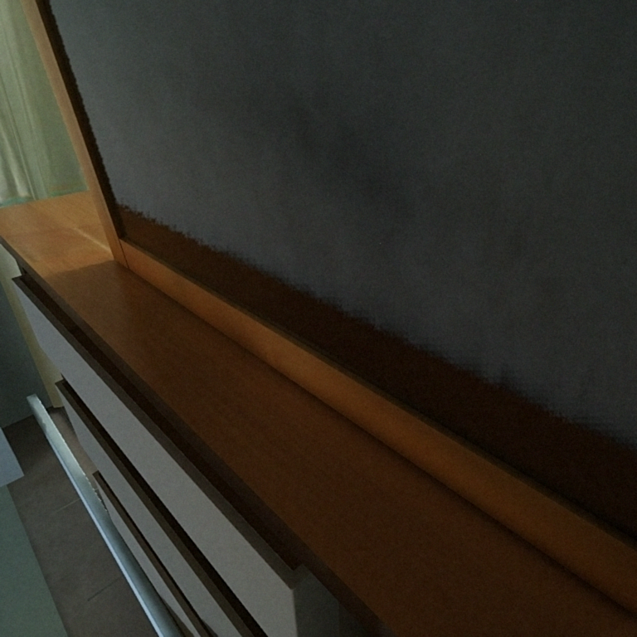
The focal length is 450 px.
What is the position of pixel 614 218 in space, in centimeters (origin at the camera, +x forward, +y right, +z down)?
(14.9, 9.8, -3.3)

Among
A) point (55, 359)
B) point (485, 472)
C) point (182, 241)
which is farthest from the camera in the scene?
point (55, 359)

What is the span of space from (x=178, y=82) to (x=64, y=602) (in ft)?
4.106

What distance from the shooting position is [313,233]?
0.270 meters

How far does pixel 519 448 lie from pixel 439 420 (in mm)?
47

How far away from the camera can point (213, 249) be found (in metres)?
0.377

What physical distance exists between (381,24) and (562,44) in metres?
0.072

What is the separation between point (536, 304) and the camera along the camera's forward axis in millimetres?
183

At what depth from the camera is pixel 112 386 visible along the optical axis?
0.505 m

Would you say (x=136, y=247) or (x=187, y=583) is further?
(x=187, y=583)

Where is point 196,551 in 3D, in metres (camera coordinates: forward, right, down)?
(0.734, -0.200, 0.380)

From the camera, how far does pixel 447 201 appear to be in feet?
0.632

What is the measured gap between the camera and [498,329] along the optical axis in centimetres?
20.2

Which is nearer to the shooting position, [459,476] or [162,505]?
[459,476]

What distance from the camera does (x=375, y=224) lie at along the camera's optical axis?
229 mm

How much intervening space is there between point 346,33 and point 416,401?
0.193m

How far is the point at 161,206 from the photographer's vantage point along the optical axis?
1.368 feet

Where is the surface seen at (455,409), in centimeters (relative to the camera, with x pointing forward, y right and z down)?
(24.5, 7.5, 5.0)

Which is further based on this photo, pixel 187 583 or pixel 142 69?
pixel 187 583

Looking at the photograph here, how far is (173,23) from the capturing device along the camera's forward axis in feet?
0.920

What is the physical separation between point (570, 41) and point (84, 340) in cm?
85.6

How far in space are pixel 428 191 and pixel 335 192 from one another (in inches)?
2.33

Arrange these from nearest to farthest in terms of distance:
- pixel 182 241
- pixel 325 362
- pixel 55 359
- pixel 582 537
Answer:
pixel 582 537 < pixel 325 362 < pixel 182 241 < pixel 55 359
